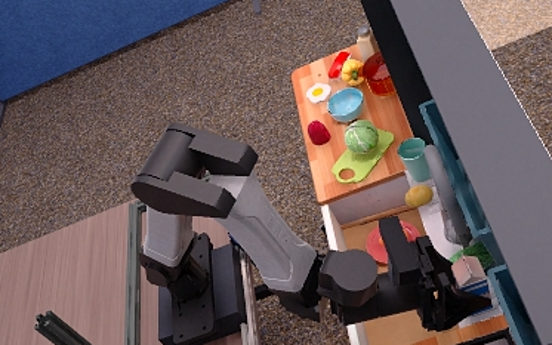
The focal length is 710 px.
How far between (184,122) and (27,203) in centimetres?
63.9

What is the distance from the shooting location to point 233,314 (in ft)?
3.642

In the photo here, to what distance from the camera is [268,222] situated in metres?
0.856

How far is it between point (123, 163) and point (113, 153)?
90mm

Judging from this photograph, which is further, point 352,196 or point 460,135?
point 352,196

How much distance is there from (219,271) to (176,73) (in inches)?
64.96

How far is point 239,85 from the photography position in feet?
8.198

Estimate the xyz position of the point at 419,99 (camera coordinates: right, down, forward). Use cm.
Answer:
(22.6, -11.4, 111.6)

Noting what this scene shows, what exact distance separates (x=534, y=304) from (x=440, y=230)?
0.710m

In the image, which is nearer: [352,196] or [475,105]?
[475,105]

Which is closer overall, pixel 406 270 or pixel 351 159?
pixel 406 270

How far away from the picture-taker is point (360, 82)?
55.24 inches

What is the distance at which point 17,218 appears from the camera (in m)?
2.520

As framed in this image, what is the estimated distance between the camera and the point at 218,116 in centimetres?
243.2

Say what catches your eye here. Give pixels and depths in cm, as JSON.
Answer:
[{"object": "blue bowl", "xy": [349, 98], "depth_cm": 139.3}, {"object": "yellow potato", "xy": [425, 196], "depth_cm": 113.9}, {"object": "green cabbage", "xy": [361, 135], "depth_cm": 123.7}, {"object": "green cutting board", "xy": [360, 171], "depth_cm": 125.9}, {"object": "reddish-brown pot", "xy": [376, 89], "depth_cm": 135.7}]

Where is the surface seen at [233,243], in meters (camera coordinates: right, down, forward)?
(-0.075, 0.124, 1.245)

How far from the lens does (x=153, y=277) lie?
1.075 metres

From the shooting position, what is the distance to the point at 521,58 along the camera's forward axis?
2.032 m
